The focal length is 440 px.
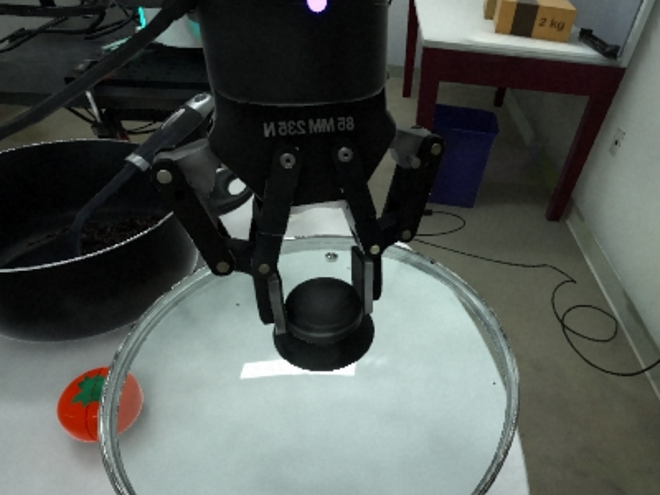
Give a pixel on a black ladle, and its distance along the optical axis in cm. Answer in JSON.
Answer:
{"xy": [42, 254], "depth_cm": 54.0}

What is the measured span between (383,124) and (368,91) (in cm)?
3.0

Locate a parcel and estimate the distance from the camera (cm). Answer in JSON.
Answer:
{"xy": [509, 9], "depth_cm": 163.6}

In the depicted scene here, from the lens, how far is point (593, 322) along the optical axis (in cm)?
143.3

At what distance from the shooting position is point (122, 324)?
48.1 centimetres

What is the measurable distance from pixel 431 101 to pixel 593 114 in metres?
0.643

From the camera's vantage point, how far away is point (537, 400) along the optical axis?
120.1 cm

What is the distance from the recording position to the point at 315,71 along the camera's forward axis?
164mm

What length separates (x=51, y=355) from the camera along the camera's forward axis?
1.535 ft

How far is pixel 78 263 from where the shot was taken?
1.368ft

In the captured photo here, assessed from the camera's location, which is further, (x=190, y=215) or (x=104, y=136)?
(x=104, y=136)

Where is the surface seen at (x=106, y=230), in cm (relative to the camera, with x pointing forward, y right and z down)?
(61.0, -27.4, -2.0)

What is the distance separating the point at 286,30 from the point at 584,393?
1.413m

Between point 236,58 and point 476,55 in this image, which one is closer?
point 236,58

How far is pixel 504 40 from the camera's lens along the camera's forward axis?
5.297 feet

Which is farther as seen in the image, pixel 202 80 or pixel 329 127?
pixel 202 80

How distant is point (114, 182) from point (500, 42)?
1.534 m

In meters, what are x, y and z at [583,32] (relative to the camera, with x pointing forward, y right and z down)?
(1.649, 1.011, -0.859)

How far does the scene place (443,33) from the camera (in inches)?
64.38
